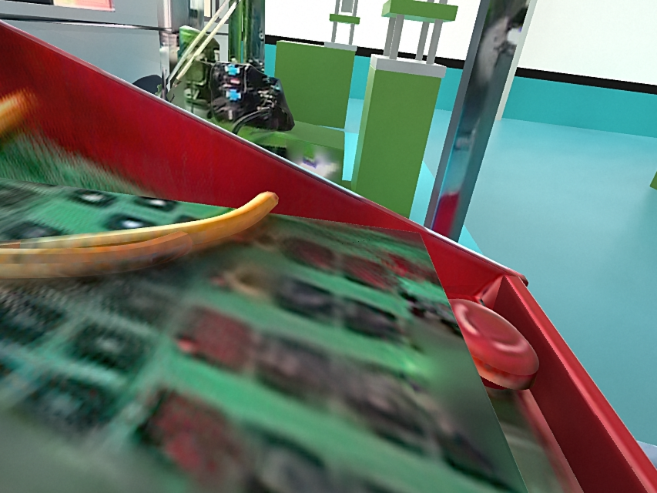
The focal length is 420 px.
> Estimate how far from the lens the spot at pixel (x=235, y=226) is. Tell me briefly.
Estimated at 5.5 inches.
> Could you estimate how far the spot at pixel (x=217, y=233) is from the camera? Tell me briefly.
5.4 inches or so.
> Depth ordering question: the spot at pixel (x=487, y=379) in front of the spot at pixel (x=69, y=246) relative to the camera?
No.
> the spot at pixel (x=64, y=236) vs the spot at pixel (x=232, y=232), which is further away
Tell me briefly.
The spot at pixel (x=232, y=232).
> What is the true 3D distance from the spot at pixel (x=167, y=227) to the spot at pixel (x=64, y=236)? Answer in a sentence.
I get 1.1 inches.
> Measure the spot at pixel (x=217, y=233) to the spot at pixel (x=69, y=246), straight line. Tell me briefly.
Best guess: 1.6 inches.
> How far is the spot at pixel (x=167, y=227) from me, looking through this camera? Tell me briefly.
Roughly 5.0 inches from the viewpoint.
> Say how far the spot at pixel (x=235, y=226) is from the spot at pixel (x=487, y=379). Tell me briefly.
About 4.4 inches apart.
